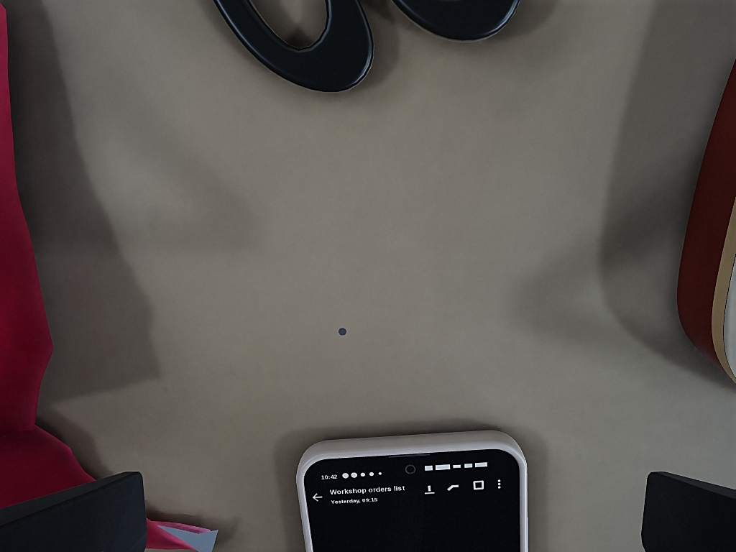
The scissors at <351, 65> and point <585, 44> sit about 6.8 centimetres from each other.
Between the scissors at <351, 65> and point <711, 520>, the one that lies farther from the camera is the scissors at <351, 65>.
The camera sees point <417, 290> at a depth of 18.6 centimetres.
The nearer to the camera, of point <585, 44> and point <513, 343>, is point <585, 44>.
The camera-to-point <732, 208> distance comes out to 15.5 centimetres.
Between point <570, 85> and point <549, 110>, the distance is 0.9 centimetres.
